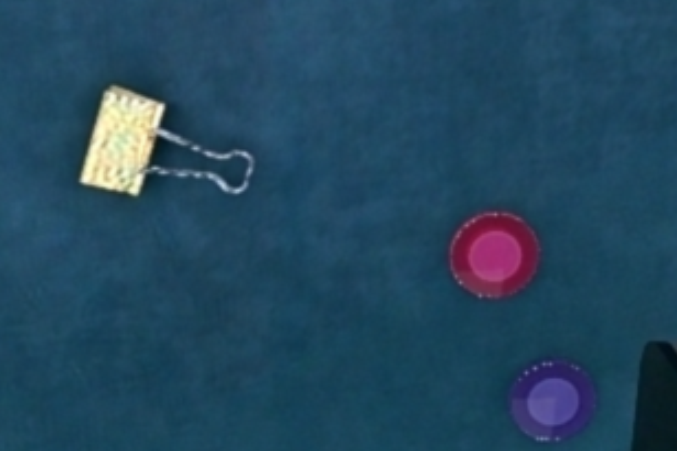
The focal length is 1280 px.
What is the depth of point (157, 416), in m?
0.458
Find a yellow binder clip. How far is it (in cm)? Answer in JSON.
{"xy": [108, 168], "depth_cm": 42.4}
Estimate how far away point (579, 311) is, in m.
0.448
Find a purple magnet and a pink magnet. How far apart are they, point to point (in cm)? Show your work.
Purple magnet: at (546, 383), depth: about 44.7 cm
Pink magnet: at (493, 245), depth: about 43.5 cm
Offset across the image: about 5.3 cm
Depth offset = 44.7 - 43.5 = 1.2 cm
Distance = sqrt(offset across the image^2 + depth offset^2) = sqrt(5.3^2 + 1.2^2) = 5.4 cm
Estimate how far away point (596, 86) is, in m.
0.430
